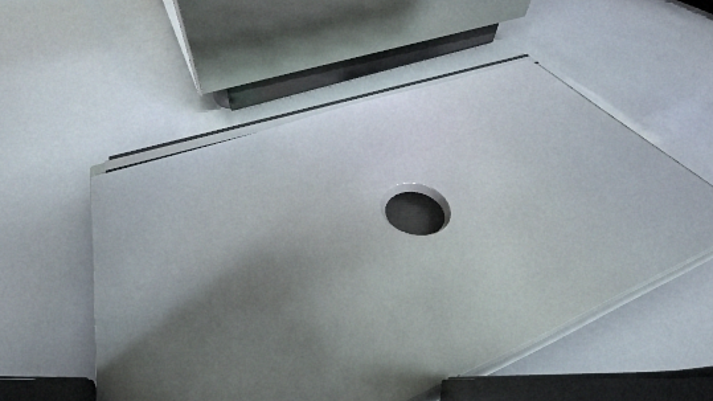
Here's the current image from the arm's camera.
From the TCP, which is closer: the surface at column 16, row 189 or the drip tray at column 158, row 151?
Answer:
the drip tray at column 158, row 151
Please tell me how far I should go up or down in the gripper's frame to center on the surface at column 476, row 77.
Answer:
up by 0.066 meters
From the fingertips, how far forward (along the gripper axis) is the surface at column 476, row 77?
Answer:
approximately 0.095 meters
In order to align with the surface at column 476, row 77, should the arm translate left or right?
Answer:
right
